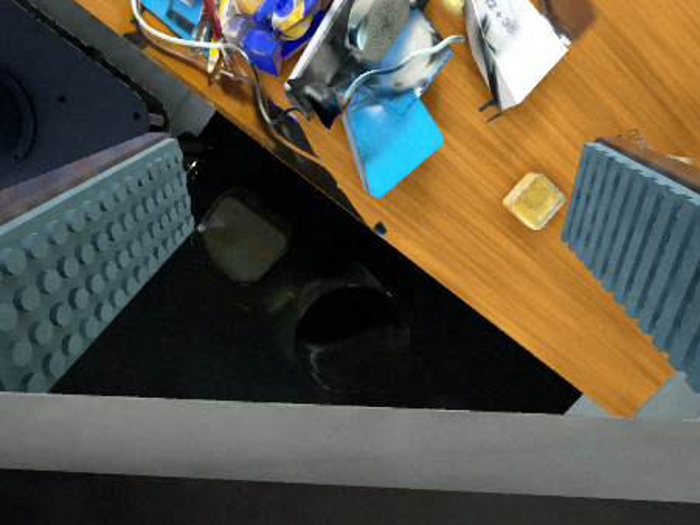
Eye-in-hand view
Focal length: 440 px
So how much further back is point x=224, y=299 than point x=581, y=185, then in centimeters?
About 106.0 cm.
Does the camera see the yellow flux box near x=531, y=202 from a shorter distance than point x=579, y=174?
No.
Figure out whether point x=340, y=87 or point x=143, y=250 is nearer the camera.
Point x=143, y=250.
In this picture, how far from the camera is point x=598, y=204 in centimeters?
About 8.7 cm.
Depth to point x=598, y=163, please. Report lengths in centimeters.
About 8.8 cm.
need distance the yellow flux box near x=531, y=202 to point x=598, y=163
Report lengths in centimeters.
About 49.5 cm.
